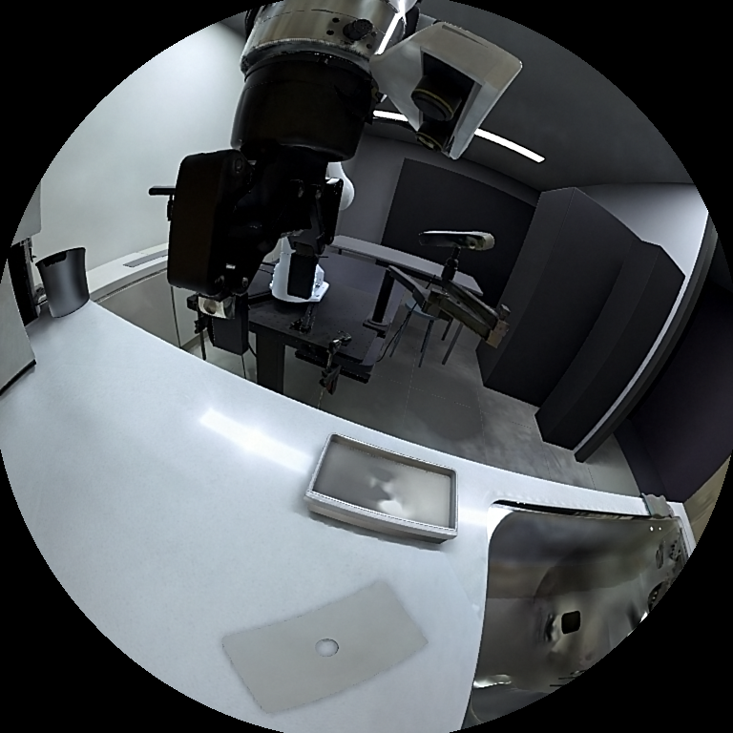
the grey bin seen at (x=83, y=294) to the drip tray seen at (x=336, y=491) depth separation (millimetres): 123
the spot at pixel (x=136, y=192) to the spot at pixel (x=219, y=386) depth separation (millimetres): 545
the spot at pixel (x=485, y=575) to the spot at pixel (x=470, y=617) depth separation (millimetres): 45
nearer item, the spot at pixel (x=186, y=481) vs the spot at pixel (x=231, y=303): spot at pixel (x=231, y=303)
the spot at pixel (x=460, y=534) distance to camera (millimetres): 255
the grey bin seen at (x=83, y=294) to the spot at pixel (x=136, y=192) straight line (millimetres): 1233
